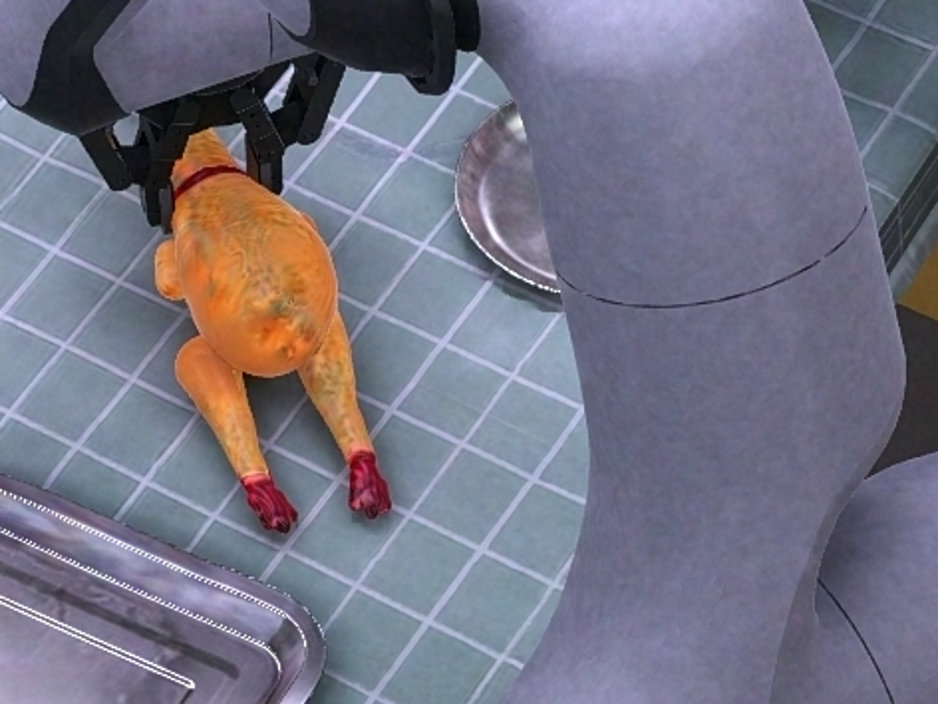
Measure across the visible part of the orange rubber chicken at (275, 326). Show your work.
Physical size ≈ 7.8 cm
Opposite edges: (179, 351), (337, 311)
Size in pixels = √((337 - 179)² + (351 - 311)²) = 163 px
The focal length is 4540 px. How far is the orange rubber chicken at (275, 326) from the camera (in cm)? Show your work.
Distance from the camera = focal length × physical size / size in pixels = 4540 × 7.8 / 163 = 217.3 cm
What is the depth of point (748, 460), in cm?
153.7
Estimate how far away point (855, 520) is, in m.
1.624
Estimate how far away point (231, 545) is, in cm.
212.0
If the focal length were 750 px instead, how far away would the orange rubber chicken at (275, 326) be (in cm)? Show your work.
Distance from the camera = focal length × physical size / size in pixels = 750 × 7.8 / 163 = 35.9 cm
